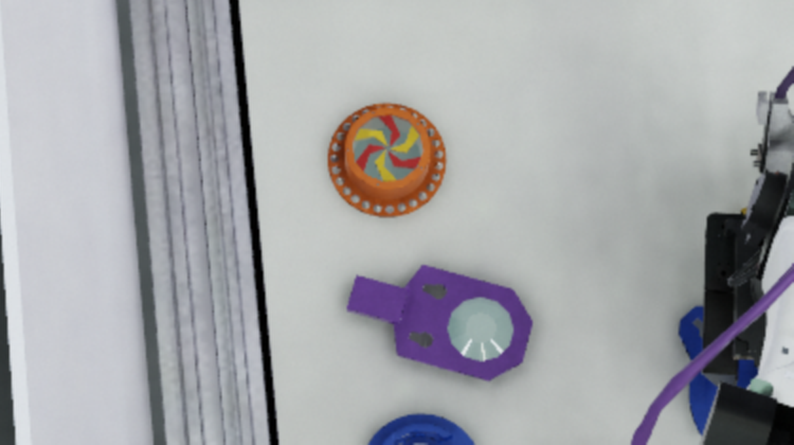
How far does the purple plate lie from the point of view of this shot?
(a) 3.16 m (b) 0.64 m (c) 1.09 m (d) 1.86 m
(d)

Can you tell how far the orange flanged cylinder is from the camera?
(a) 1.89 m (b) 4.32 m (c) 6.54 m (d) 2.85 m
(a)

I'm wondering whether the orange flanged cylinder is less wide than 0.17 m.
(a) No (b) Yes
(b)

